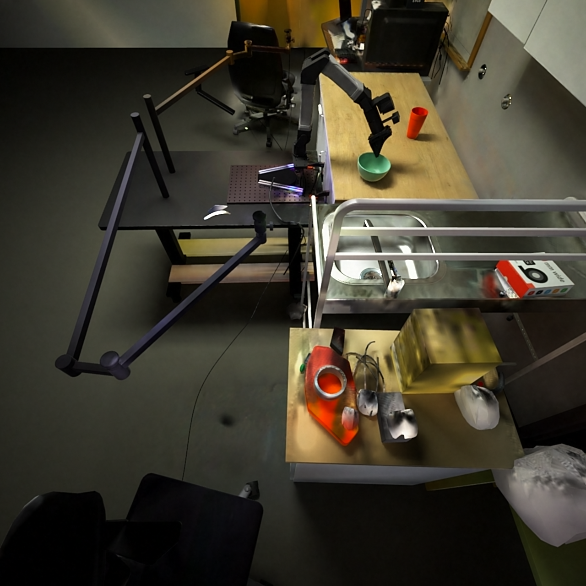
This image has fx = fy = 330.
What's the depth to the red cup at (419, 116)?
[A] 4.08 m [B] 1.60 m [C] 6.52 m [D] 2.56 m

B

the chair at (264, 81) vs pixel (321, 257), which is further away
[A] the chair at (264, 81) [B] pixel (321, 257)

A

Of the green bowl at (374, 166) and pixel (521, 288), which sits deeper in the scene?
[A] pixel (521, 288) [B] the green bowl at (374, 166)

B

